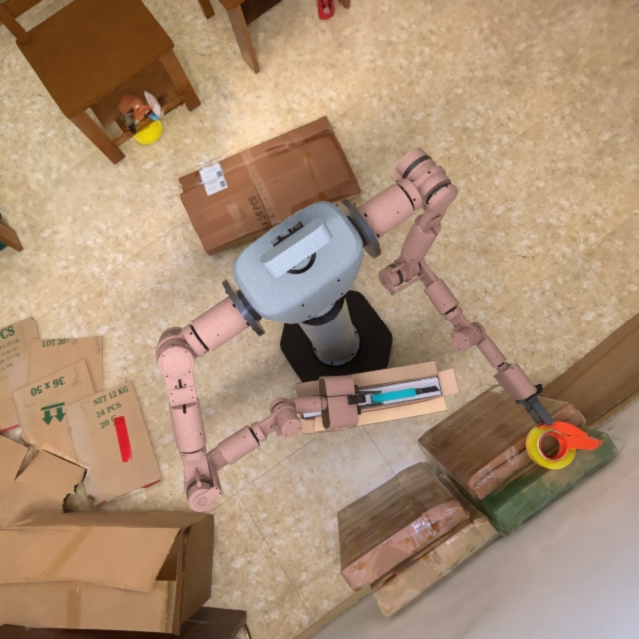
Query: Which is farther out, the flattened printed cardboard sheet located at (110, 468) or the brown taped box located at (389, 535)?
Result: My answer is the flattened printed cardboard sheet.
Query: Is the blue utility knife located at (381, 397) in front of the wooden chair located at (102, 58), as seen from the camera? (yes/no)
Result: yes
Query: how far away is the brown open cardboard box located at (111, 593) from the camera in this shot
Result: It's roughly 1.92m from the lens.
Query: Now determine: the spot at pixel (23, 488) or the spot at pixel (53, 594), which is farther from the camera?
Result: That would be the spot at pixel (23, 488).
Query: What depth would a depth sensor at the camera report for the flat brown cardboard parcel located at (320, 165)?
Result: That's 2.55m.
Query: From the camera, how far is the spot at pixel (52, 443)?
Result: Somewhere near 2.46m.
Query: Could you estimate how far the spot at pixel (422, 564) is from the camera?
Result: Approximately 1.62m.
